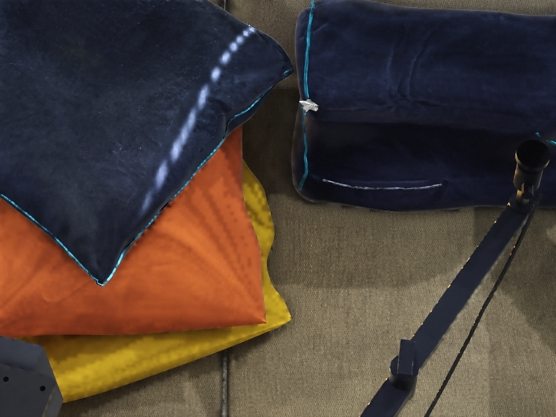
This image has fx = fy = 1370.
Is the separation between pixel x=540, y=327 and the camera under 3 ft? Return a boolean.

false

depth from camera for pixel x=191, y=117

5.8 ft

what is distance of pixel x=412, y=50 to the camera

6.1 ft

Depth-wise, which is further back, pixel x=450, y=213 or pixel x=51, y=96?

pixel x=450, y=213

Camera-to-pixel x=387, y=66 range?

6.0 ft

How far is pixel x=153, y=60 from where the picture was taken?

5.8 ft

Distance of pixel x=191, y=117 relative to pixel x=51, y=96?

0.6 ft

